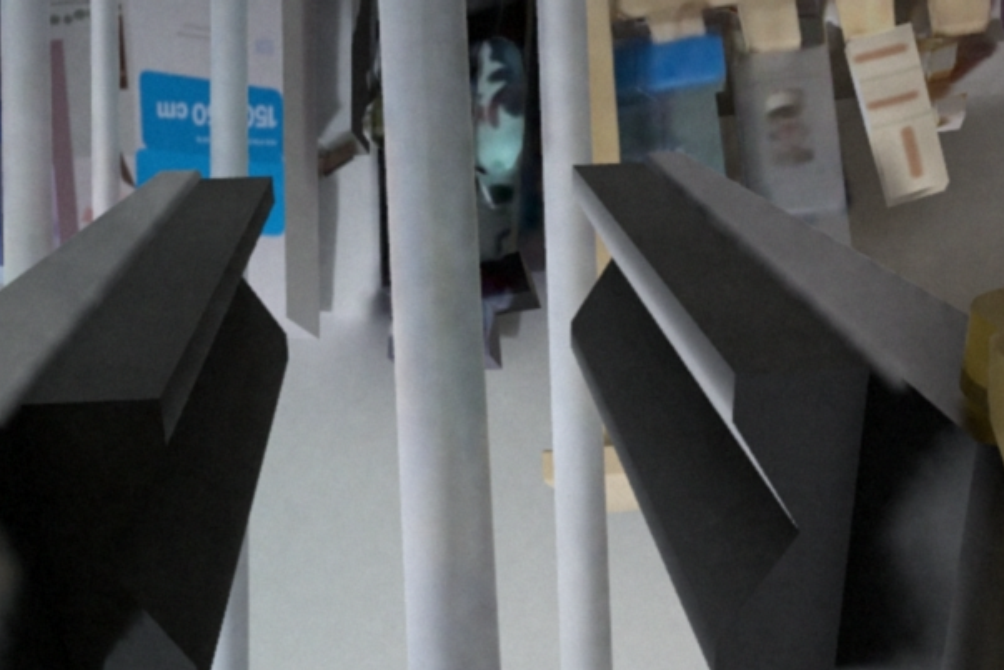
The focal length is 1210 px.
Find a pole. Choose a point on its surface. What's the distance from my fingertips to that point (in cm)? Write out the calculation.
Where the fingertips would meet: pixel (426, 264), depth ≈ 13.1 cm
Pole: pixel (450, 252), depth ≈ 15.5 cm
Ahead = object depth - fingertip depth = 15.5 - 13.1 = 2.4 cm
Right of the fingertips ≈ 0.3 cm
Down from the fingertips ≈ -0.6 cm
Distance = √(ahead² + right² + down²) = √(2.4² + 0.3² + (-0.6)²) = 2.5 cm
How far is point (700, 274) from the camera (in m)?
0.086
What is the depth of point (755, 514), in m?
0.077
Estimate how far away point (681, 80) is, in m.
1.201
